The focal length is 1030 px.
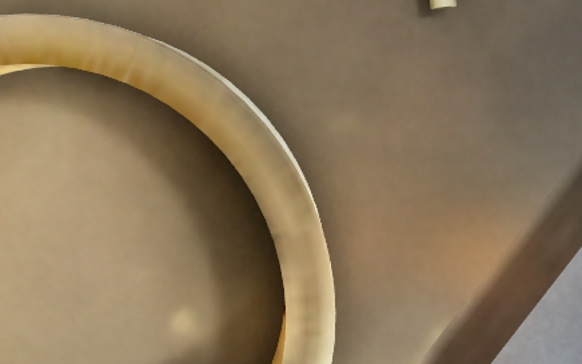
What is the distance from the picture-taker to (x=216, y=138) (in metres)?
0.146

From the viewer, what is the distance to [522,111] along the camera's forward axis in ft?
0.552

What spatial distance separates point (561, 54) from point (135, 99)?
0.070 meters

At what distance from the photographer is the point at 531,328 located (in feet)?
2.410

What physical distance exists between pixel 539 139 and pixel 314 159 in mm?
37

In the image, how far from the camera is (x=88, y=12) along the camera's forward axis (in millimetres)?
166

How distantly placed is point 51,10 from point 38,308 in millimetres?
49

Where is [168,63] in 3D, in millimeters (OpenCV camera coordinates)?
(-17, -17, 144)

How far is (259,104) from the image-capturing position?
16.8cm

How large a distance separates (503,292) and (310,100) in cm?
4.7

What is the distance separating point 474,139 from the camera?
6.64 inches

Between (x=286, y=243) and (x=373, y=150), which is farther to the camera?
(x=373, y=150)

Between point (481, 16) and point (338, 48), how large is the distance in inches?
0.93

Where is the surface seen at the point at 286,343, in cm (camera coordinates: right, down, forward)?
(-0.1, 2.3, 14.8)

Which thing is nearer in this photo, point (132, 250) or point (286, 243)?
point (286, 243)

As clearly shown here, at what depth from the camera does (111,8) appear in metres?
0.166

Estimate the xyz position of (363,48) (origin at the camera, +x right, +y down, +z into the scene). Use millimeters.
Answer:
(12, -22, 167)

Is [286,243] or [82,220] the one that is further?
[82,220]

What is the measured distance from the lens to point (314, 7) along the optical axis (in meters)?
0.166

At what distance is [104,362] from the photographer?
0.172 m

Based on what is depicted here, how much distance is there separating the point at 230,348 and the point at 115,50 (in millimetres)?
56
